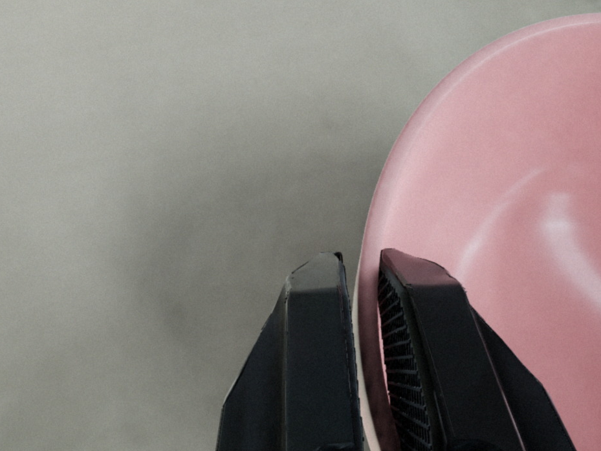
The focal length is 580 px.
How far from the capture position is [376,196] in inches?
3.70

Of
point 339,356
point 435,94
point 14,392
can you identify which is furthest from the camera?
point 14,392

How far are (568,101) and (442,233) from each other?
4.2cm

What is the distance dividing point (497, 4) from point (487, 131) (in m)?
0.132

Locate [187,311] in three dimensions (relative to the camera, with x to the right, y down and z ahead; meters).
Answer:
(-0.033, 0.025, 0.171)

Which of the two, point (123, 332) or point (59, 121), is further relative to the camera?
point (59, 121)

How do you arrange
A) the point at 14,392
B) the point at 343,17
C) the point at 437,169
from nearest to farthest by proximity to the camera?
the point at 437,169 < the point at 14,392 < the point at 343,17

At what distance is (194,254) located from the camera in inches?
6.99

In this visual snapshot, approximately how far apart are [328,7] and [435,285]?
17.4 centimetres

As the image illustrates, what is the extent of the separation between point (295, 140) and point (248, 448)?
0.147 metres

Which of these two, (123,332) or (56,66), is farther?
(56,66)

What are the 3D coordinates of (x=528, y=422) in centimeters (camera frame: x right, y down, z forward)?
(2.5, 2.2, 6.2)

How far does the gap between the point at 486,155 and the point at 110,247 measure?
0.357 ft

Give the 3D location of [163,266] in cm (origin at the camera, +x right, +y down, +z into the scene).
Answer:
(-4.1, 1.2, 17.5)

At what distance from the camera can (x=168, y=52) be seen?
0.203 m

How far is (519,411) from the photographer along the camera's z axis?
0.064 metres

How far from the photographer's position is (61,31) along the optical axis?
0.652 feet

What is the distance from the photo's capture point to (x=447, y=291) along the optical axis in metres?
0.073

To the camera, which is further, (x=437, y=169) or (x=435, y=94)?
(x=437, y=169)

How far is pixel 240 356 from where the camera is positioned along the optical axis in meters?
0.168

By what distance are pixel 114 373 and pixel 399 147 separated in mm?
107

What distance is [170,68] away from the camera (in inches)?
7.91

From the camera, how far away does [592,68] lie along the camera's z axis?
129mm
